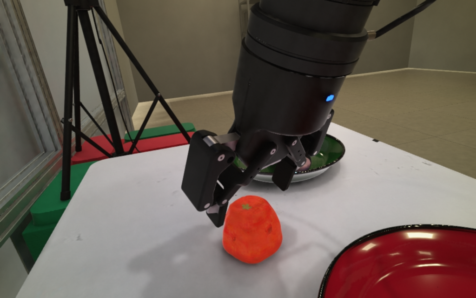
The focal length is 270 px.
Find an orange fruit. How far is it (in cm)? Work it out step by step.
Location: (259, 241)
Endpoints: (250, 263), (256, 196)
Apparent span = √((256 − 250)² + (263 − 196)²) = 67 px
True span ≈ 7.0 cm
Distance = focal length × true span ÷ apparent span = 270 × 7.0 ÷ 67 = 28.2 cm
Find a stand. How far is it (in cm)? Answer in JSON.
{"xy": [74, 74], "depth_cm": 77.2}
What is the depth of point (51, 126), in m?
0.830
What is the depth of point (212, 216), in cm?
25.0
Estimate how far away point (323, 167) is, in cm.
40.1
